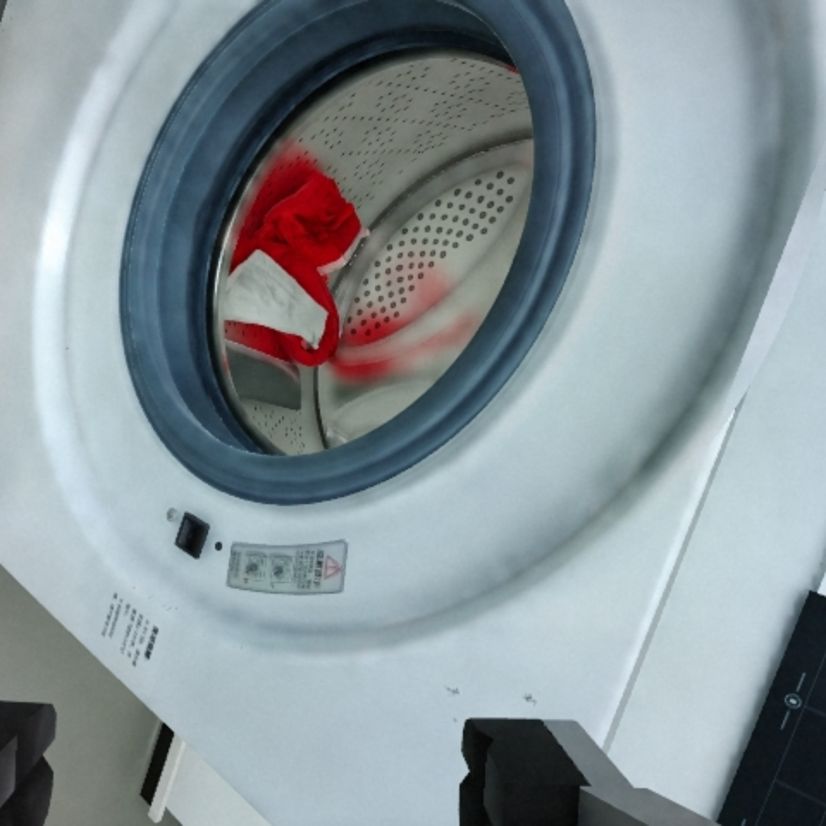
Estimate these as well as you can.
From the wrist camera's point of view, how high or low is the spot at [764, 40] relative to the gripper's aim (inches)? Digits only. Count up as positive.
Answer: +7.5
left/right distance from the fingertips to the spot at [749, 207]
(in inches) Digits only. Positive means right.
Answer: +6.8
In the gripper frame, how far must I translate up or down so I'm aligned with the spot at [496, 425] (inches)? Digits only. Positive means up.
Answer: +1.6
